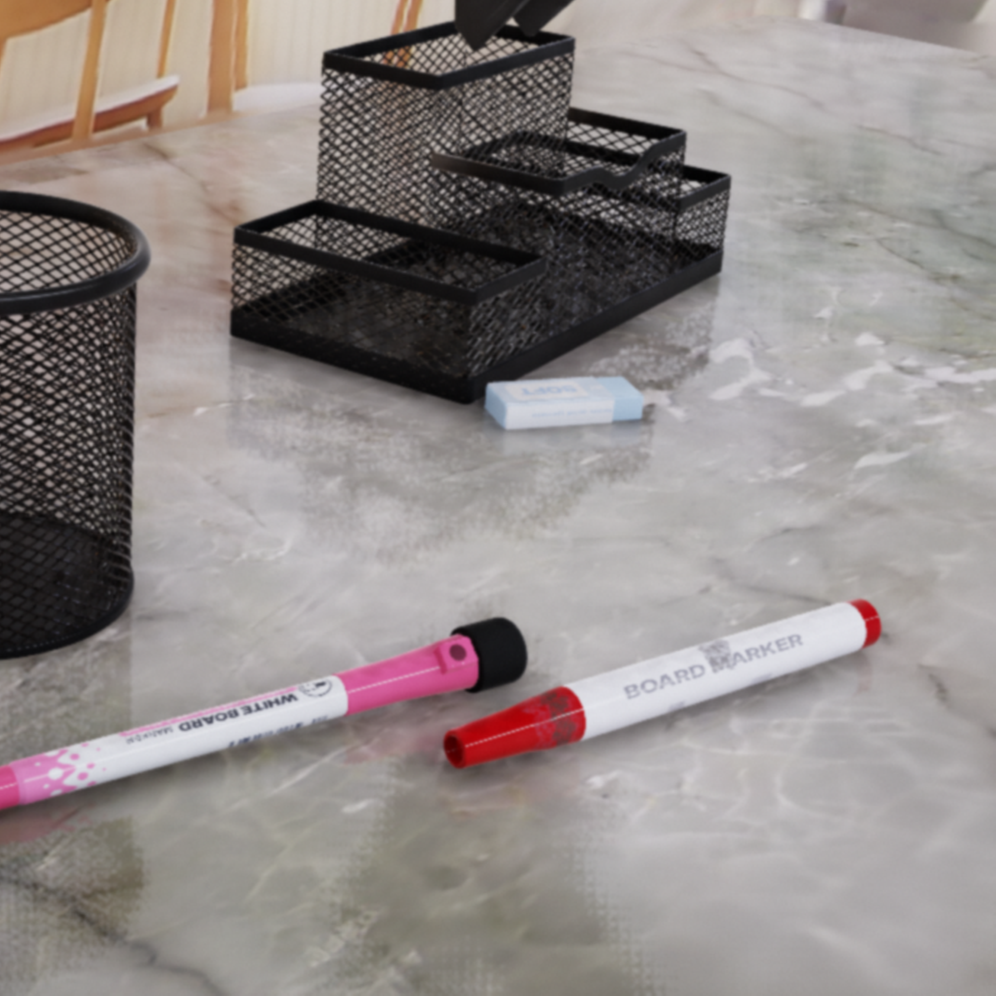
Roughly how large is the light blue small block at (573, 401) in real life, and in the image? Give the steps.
True size ≈ 5.4 cm
Edges: (484, 407), (643, 397)
Apparent size = √((643 − 484)² + (407 − 397)²) = 159 px
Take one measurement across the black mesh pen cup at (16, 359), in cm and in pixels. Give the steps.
True size ≈ 12.7 cm
Edges: (16, 191), (16, 658)
Apparent size = 658 − 191 = 467 px
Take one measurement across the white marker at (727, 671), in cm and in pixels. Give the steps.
True size ≈ 1.4 cm
Edges: (717, 639), (733, 691)
Apparent size = √((733 − 717)² + (691 − 639)²) = 54 px
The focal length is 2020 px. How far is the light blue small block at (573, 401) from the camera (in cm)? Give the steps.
Distance from the camera = focal length × true size ÷ apparent size = 2020 × 5.4 ÷ 159 = 68.6 cm
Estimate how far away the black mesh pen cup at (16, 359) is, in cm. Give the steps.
Distance from the camera = focal length × true size ÷ apparent size = 2020 × 12.7 ÷ 467 = 54.9 cm
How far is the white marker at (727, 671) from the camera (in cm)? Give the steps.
Distance from the camera = focal length × true size ÷ apparent size = 2020 × 1.4 ÷ 54 = 52.4 cm
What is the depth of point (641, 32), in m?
1.339
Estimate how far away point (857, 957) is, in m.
0.417
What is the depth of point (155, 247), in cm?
82.9
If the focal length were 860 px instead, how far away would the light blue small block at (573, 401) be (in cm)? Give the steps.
Distance from the camera = focal length × true size ÷ apparent size = 860 × 5.4 ÷ 159 = 29.2 cm
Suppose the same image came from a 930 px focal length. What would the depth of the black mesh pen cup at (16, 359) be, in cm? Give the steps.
Distance from the camera = focal length × true size ÷ apparent size = 930 × 12.7 ÷ 467 = 25.3 cm
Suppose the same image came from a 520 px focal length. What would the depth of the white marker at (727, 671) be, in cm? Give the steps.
Distance from the camera = focal length × true size ÷ apparent size = 520 × 1.4 ÷ 54 = 13.5 cm
